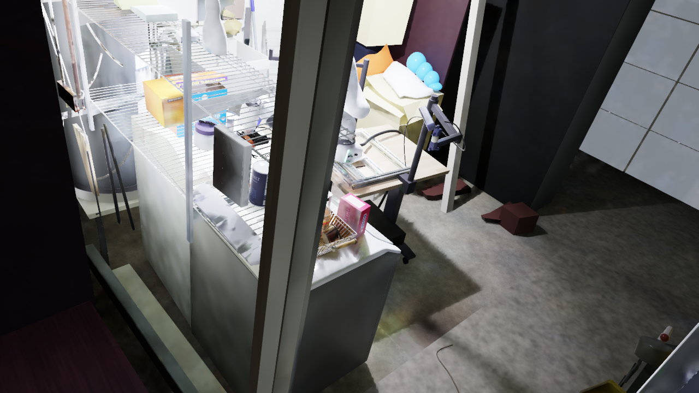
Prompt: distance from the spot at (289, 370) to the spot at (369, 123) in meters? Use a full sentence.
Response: As the crow flies, the spot at (289, 370) to the spot at (369, 123) is 2.65m.

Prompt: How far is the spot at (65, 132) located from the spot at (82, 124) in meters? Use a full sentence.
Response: The spot at (82, 124) lies at a distance from the spot at (65, 132) of about 0.58m.

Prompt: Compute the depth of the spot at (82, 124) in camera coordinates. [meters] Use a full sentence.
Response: The distance from the camera to the spot at (82, 124) is 2.10m.

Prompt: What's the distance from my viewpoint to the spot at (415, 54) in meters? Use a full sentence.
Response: From the lens, the spot at (415, 54) is about 3.67m away.

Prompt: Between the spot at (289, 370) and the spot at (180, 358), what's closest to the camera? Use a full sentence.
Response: Between the spot at (289, 370) and the spot at (180, 358), the one more in the foreground is the spot at (289, 370).

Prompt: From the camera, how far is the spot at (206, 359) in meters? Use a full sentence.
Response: The spot at (206, 359) is at a depth of 2.46m.

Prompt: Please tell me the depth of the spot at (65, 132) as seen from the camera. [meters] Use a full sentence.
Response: The spot at (65, 132) appears at a camera distance of 2.56m.

